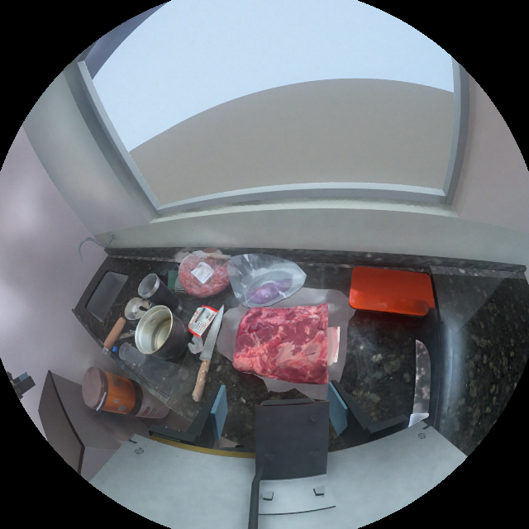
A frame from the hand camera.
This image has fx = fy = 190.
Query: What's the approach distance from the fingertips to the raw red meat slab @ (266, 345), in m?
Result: The approach-axis offset between the TCP and the raw red meat slab @ (266, 345) is 0.326 m.
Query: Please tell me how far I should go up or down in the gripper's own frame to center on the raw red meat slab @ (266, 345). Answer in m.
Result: The TCP, moving up or down in the tool frame to center on the raw red meat slab @ (266, 345), needs to go 0.071 m down.
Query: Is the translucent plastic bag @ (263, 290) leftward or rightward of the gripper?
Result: The lateral correction needed for the translucent plastic bag @ (263, 290) is to the left.
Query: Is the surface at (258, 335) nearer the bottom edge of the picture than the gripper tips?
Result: No.
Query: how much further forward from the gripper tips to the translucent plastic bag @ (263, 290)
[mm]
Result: For the fingertips to be even with the translucent plastic bag @ (263, 290), the arm must advance 423 mm.
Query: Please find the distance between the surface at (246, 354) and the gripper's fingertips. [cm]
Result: Measured at the fingertips, my distance to the surface at (246, 354) is 35.0 cm.
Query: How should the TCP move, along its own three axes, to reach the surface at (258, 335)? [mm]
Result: In the end effector's own frame, reaching the surface at (258, 335) takes a move of 26 mm to the left, 50 mm down and 343 mm forward.
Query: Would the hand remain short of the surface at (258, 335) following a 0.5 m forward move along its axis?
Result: no
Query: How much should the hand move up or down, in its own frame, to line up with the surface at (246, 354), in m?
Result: For the arm to point straight at the surface at (246, 354), its up/down shift in the tool frame is 0.099 m down.
